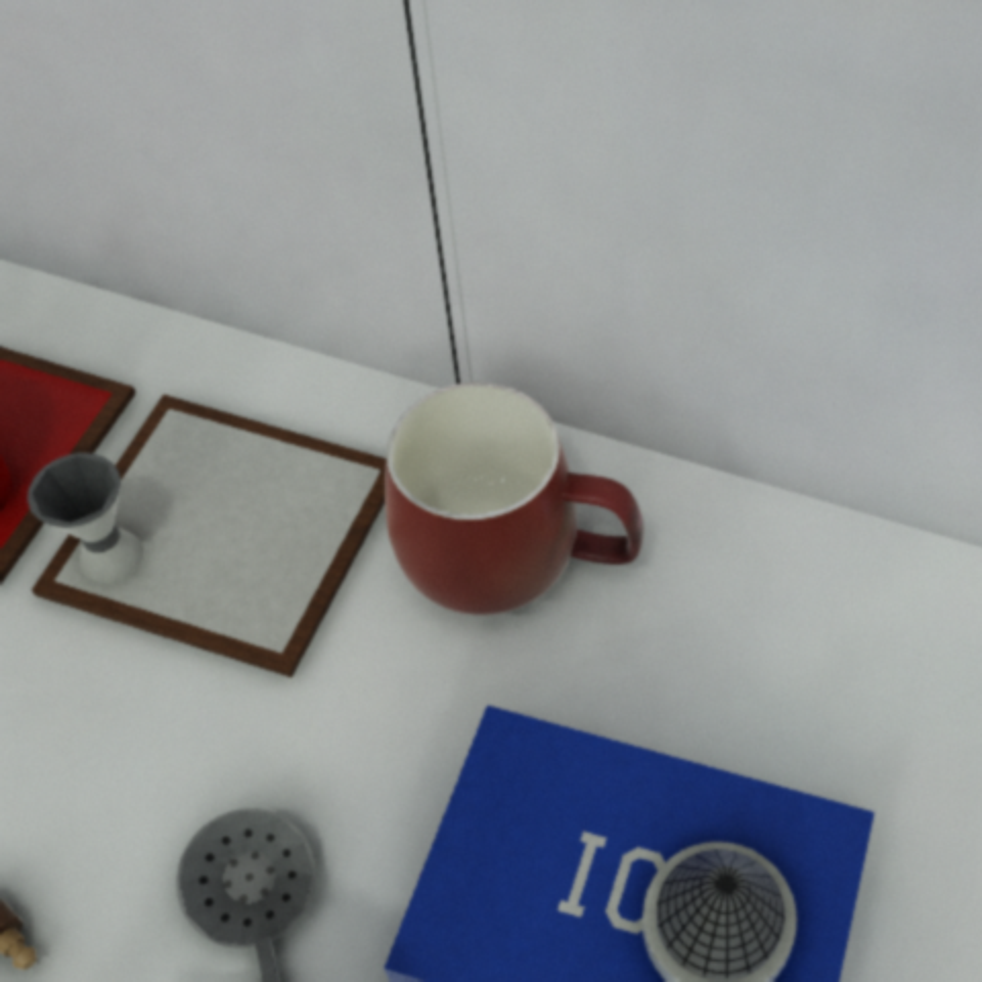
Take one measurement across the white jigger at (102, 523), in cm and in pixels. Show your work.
Real size ~ 6.9 cm
Edges: (50, 462), (138, 566)
Size in the image = sqrt((138 - 50)**2 + (566 - 462)**2) = 136 px
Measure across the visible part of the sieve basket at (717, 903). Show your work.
Real size ~ 6.0 cm
Edges: (642, 912), (795, 912)
Size in the image = 795 - 642 = 153 px
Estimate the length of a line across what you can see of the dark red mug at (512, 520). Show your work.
Real size ~ 10.9 cm
Edges: (456, 385), (543, 595)
Size in the image = sqrt((543 - 456)**2 + (595 - 385)**2) = 227 px
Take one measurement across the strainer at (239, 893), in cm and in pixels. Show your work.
Real size ~ 5.8 cm
Edges: (220, 944), (271, 812)
Size in the image = sqrt((271 - 220)**2 + (944 - 812)**2) = 142 px
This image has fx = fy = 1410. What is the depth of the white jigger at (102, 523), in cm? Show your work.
Distance = focal length * real size / size in the image = 1410 * 6.9 / 136 = 71.5 cm
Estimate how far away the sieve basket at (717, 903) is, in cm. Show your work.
Distance = focal length * real size / size in the image = 1410 * 6.0 / 153 = 55.3 cm
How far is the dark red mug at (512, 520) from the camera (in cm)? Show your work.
Distance = focal length * real size / size in the image = 1410 * 10.9 / 227 = 67.7 cm
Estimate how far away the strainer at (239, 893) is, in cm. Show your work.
Distance = focal length * real size / size in the image = 1410 * 5.8 / 142 = 57.6 cm
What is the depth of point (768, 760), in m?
0.66
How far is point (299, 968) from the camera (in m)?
0.60
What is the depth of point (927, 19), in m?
0.50
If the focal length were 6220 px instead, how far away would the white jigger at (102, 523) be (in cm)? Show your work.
Distance = focal length * real size / size in the image = 6220 * 6.9 / 136 = 315.6 cm
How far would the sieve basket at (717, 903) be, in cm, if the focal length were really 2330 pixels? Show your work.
Distance = focal length * real size / size in the image = 2330 * 6.0 / 153 = 91.4 cm
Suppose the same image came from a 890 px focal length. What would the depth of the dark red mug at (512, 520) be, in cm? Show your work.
Distance = focal length * real size / size in the image = 890 * 10.9 / 227 = 42.7 cm
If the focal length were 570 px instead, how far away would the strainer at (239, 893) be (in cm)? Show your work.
Distance = focal length * real size / size in the image = 570 * 5.8 / 142 = 23.3 cm
